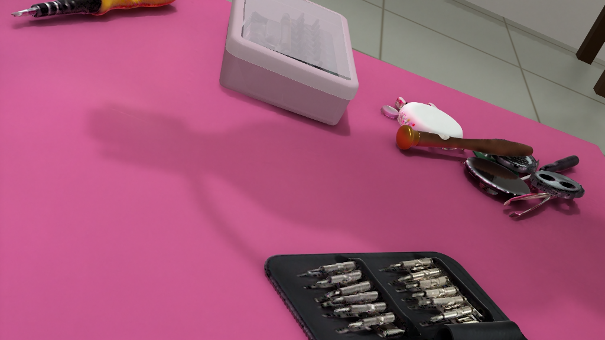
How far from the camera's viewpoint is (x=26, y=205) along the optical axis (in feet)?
1.08

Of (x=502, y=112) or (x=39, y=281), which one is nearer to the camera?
(x=39, y=281)

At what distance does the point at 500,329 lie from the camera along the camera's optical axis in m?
0.36

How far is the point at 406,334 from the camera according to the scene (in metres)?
0.35

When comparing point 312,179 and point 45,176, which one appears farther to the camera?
point 312,179

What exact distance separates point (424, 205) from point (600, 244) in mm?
117

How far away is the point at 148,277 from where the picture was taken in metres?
0.32

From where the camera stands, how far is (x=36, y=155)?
1.177 ft

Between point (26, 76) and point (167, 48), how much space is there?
10.4cm

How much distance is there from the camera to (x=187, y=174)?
392mm

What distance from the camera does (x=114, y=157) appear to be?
0.38m

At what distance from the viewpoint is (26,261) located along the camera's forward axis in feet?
0.99

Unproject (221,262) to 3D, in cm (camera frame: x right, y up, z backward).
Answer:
(-3.1, -3.6, -34.6)

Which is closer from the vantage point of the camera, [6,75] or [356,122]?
[6,75]

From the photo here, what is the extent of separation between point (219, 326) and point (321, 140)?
0.18 m

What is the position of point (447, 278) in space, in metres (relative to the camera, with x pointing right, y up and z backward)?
(0.063, -0.047, -0.387)

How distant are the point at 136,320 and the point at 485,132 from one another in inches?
13.34
